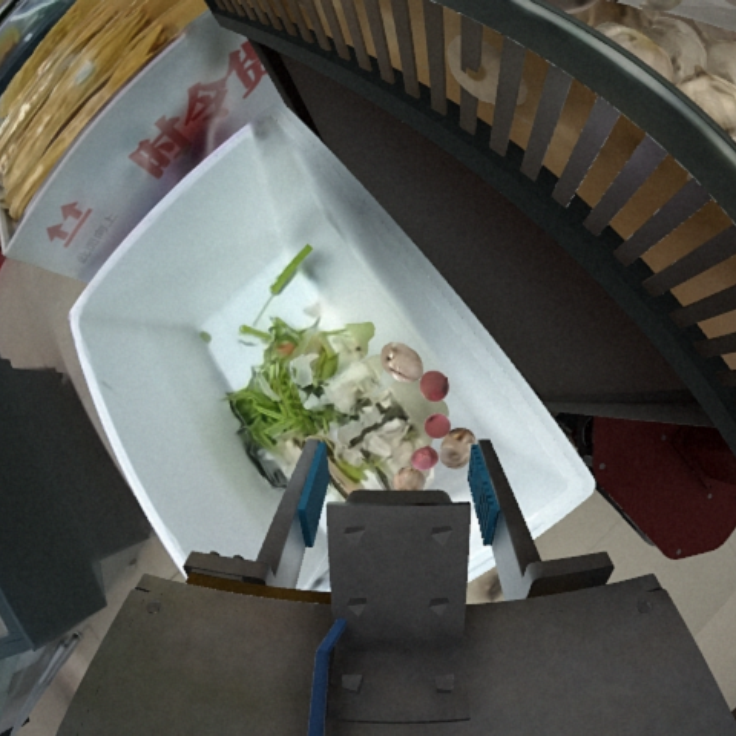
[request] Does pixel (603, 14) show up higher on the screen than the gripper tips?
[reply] Yes.
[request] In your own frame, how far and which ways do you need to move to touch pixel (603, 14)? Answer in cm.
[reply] I'd say 13.0 cm to the right, 26.2 cm up and 6.6 cm forward.
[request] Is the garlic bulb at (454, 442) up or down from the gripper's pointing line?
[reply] To aim directly at the garlic bulb at (454, 442), the end effector must shift, in its own frame, down.
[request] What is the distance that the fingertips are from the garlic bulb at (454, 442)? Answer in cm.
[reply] I estimate 40.4 cm.
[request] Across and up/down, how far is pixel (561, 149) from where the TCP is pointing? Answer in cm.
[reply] Slide 10.1 cm to the right and 15.9 cm up.
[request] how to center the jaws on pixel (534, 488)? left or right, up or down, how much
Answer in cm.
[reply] Jog 14.1 cm to the right and 14.5 cm down.
